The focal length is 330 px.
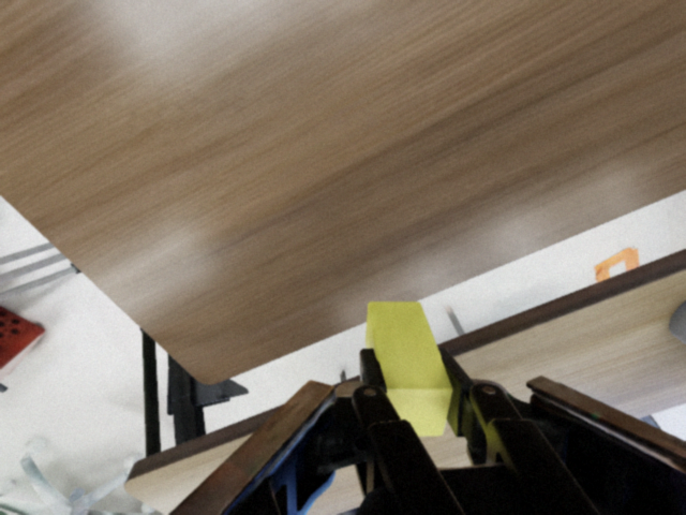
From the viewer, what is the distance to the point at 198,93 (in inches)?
9.91

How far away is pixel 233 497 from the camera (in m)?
0.069

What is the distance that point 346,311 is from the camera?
1.185ft

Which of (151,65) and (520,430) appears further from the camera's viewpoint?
(151,65)

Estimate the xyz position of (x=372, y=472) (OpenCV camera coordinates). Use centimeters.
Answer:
(0.8, 5.8, 9.0)

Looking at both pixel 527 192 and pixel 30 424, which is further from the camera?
pixel 30 424

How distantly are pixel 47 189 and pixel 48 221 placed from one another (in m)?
0.031

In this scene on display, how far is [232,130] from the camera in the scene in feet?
0.871

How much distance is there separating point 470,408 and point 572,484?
4.8 centimetres

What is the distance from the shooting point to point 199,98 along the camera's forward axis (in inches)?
9.96

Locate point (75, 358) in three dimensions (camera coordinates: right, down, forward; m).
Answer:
(-1.026, 0.388, 1.278)

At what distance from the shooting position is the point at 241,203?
0.968 ft

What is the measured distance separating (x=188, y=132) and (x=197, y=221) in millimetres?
76

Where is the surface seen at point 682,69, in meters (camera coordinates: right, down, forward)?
(0.268, -0.149, 0.264)

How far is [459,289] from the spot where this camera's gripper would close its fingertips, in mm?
1143

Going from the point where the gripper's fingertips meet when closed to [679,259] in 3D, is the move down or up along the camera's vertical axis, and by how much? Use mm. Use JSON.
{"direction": "up", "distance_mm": 52}

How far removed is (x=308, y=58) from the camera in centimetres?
24.5

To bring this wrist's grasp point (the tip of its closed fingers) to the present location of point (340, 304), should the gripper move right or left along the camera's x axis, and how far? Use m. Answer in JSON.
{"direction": "left", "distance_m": 0.032}

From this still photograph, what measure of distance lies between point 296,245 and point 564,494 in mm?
272

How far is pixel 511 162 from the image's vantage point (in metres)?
0.292

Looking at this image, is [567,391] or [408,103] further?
[408,103]

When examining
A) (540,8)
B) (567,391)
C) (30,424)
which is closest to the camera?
(567,391)

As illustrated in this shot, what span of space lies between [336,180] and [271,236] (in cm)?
8.0

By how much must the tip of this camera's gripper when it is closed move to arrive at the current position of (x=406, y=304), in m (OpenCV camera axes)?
(0.006, -0.028, 0.018)

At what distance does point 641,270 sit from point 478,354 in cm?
11.3

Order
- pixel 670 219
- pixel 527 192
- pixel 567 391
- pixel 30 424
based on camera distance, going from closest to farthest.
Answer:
pixel 567 391 < pixel 527 192 < pixel 670 219 < pixel 30 424

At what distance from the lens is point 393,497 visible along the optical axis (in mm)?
73
